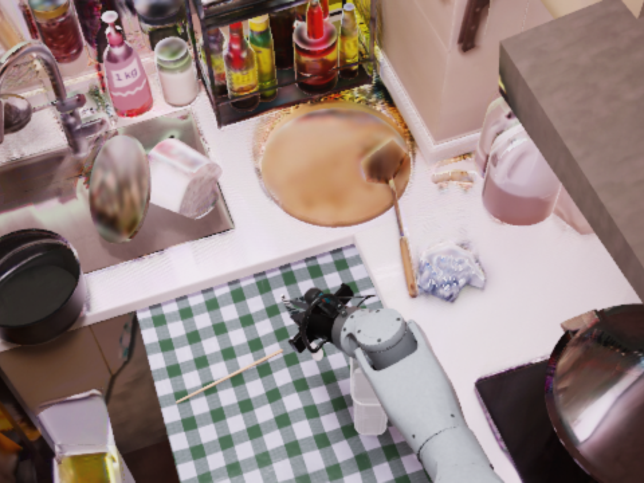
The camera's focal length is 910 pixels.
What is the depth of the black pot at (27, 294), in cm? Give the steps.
Physical span ≈ 24.9 cm
Edge pixels: (1, 236), (53, 340)
Span in pixels = √((53 − 1)² + (340 − 236)²) = 116 px
Distance = focal length × physical span ÷ span in pixels = 910 × 24.9 ÷ 116 = 195.3 cm
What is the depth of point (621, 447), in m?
1.447
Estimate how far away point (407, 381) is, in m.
1.301
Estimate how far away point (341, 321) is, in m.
1.445
